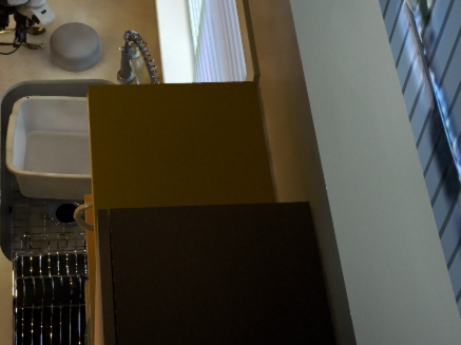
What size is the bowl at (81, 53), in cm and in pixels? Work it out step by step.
Physical size ≈ 16.9 cm
Edges: (48, 46), (101, 46)
Apparent size = 101 − 48 = 53 px
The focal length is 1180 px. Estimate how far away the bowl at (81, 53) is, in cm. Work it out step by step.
Distance from the camera = focal length × physical size ÷ apparent size = 1180 × 16.9 ÷ 53 = 376.3 cm
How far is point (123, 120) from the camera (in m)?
2.136
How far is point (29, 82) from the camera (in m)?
3.780
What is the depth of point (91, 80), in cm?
380.0
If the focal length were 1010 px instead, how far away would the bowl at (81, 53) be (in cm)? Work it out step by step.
Distance from the camera = focal length × physical size ÷ apparent size = 1010 × 16.9 ÷ 53 = 322.1 cm
